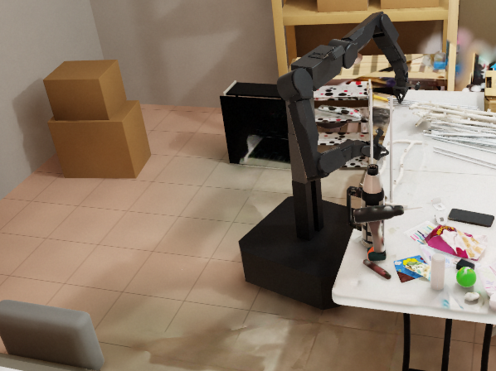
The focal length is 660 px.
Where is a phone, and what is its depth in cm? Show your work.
Location: (486, 219)
Edges: (449, 213), (493, 221)
Span in the image = √((493 - 449)² + (221 - 213)²) = 45 px
Actual span ≈ 17.4 cm
Depth = focal length · actual span / span in the image = 660 · 17.4 / 45 = 255.2 cm
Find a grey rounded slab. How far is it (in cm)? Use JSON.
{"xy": [81, 319], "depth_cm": 296.7}
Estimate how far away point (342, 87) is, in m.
4.357
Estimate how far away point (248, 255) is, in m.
3.421
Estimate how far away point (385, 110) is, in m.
4.573
